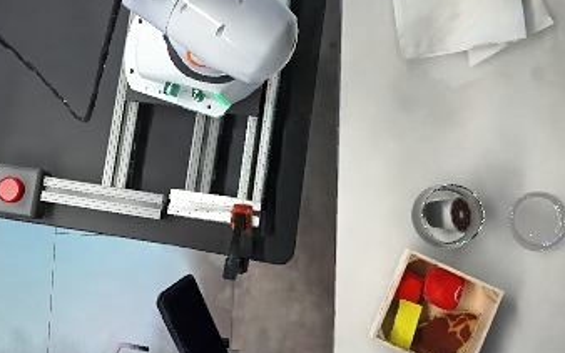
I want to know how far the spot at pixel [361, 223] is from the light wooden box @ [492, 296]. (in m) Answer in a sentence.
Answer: distance from the spot at pixel [361, 223] to the light wooden box @ [492, 296] is roughly 0.20 metres
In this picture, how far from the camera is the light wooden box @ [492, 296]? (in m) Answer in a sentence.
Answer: From the look of it, the light wooden box @ [492, 296] is 1.20 metres from the camera.
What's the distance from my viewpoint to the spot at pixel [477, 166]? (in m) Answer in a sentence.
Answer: From the look of it, the spot at pixel [477, 166] is 1.28 metres from the camera.
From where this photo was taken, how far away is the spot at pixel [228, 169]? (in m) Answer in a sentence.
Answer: The depth at the spot at pixel [228, 169] is 1.33 metres.
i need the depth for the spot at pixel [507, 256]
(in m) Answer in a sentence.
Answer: From the look of it, the spot at pixel [507, 256] is 1.27 metres from the camera.
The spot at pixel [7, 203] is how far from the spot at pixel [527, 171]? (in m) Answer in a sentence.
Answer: Between the spot at pixel [527, 171] and the spot at pixel [7, 203], the distance is 0.77 metres.
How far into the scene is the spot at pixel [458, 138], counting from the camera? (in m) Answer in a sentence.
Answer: In this image, the depth of the spot at pixel [458, 138] is roughly 1.28 metres.
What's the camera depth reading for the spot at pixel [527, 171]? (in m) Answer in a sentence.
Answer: From where the picture was taken, the spot at pixel [527, 171] is about 1.28 metres away.
